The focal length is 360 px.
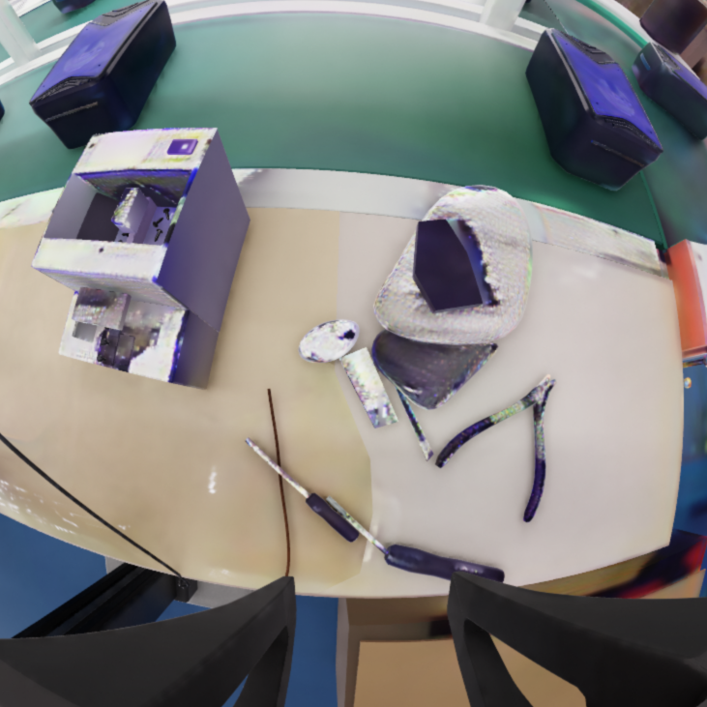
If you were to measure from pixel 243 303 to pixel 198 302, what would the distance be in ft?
0.235

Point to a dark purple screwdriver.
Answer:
(435,563)

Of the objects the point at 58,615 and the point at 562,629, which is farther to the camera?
the point at 58,615

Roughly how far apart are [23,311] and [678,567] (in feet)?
4.919

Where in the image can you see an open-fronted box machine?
(171,313)

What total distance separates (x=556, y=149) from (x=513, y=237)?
199 mm

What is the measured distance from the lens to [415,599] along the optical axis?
64.3 cm

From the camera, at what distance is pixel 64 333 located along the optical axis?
0.224 meters

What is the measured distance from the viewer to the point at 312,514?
292mm

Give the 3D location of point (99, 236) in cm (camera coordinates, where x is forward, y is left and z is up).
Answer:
(22.3, 20.0, 9.2)

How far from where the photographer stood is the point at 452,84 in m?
0.390

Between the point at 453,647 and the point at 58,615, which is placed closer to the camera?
the point at 58,615

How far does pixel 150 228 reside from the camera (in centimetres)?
23.7

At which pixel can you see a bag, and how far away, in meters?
(470,236), 0.293 meters

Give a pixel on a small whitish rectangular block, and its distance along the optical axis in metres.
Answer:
(374,401), 0.304 metres

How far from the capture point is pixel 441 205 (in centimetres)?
30.3

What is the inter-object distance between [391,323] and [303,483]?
0.155 m

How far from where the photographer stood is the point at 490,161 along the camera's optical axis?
36.8 centimetres

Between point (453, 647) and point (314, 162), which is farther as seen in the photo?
point (453, 647)

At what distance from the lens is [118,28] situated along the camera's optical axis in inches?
10.27

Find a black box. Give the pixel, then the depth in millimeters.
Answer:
(620, 136), 286 millimeters

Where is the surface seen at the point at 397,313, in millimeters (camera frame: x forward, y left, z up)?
(279, -35, 31)
